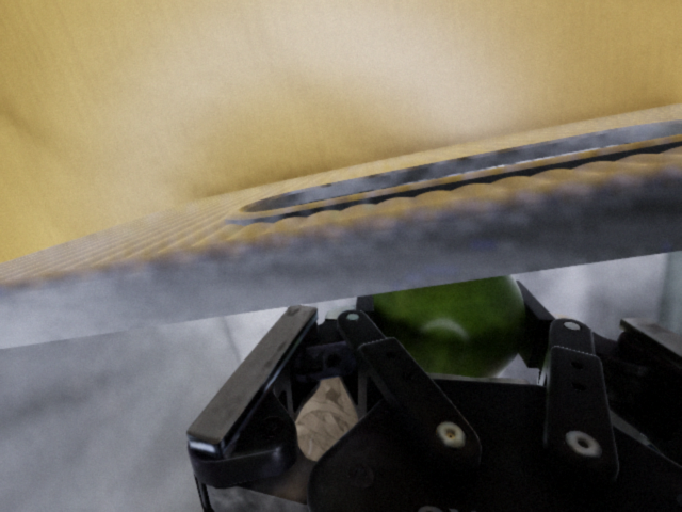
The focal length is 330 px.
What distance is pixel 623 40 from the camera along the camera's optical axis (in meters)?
0.15

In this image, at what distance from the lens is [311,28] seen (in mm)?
160

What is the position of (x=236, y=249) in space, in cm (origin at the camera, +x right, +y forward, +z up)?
(-0.9, 2.8, 0.1)

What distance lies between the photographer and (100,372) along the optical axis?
0.423ft

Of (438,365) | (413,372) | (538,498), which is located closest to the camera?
(538,498)

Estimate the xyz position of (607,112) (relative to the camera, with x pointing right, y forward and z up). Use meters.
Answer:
(0.132, 0.164, 0.071)

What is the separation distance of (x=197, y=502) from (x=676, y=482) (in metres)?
0.19

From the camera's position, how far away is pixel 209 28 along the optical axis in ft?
0.53

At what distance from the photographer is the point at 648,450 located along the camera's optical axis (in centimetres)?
7.2

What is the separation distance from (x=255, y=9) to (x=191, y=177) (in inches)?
3.62

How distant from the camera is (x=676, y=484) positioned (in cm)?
6.5

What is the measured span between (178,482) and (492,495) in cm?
15.8

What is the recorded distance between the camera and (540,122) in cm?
16.7

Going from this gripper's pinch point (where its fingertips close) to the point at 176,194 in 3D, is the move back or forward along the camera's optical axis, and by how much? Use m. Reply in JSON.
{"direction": "forward", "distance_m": 0.028}

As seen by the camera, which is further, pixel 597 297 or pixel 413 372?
pixel 597 297

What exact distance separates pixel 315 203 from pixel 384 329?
0.08 metres

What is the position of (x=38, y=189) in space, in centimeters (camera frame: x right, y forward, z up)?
(-18.3, 20.0, 4.0)

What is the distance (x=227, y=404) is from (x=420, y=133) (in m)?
0.15

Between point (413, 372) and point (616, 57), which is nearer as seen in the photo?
point (413, 372)

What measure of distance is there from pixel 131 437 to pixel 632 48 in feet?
0.93

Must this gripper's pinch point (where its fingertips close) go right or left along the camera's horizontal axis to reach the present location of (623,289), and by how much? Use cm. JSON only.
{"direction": "right", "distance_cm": 11.9}

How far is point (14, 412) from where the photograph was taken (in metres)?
0.10

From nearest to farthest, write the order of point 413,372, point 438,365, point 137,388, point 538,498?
point 538,498
point 413,372
point 438,365
point 137,388

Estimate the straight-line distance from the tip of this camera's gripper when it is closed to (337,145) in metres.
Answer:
0.09

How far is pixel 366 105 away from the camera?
170 mm

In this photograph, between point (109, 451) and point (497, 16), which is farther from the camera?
point (497, 16)

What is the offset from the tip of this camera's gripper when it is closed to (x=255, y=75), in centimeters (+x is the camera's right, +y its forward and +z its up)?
(-9.1, 0.1, 11.1)
